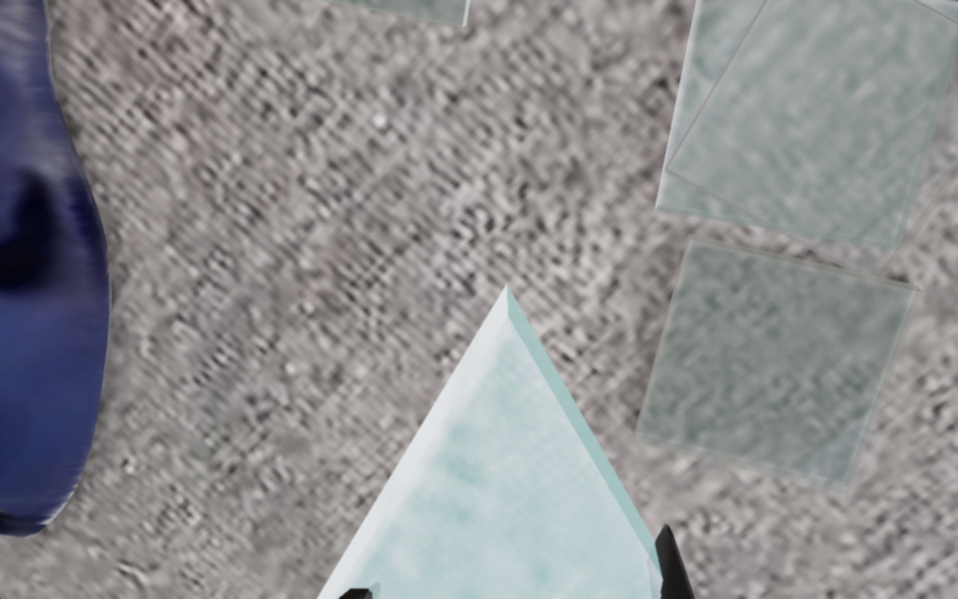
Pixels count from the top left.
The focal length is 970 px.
1. What depth does the camera see the glass square at [775, 341] at? Reply in plain English.
21.1 cm.
2. I'd like to know the width of the glass square at [775, 341]. Reply in plain English.
Probably around 5.0 cm.
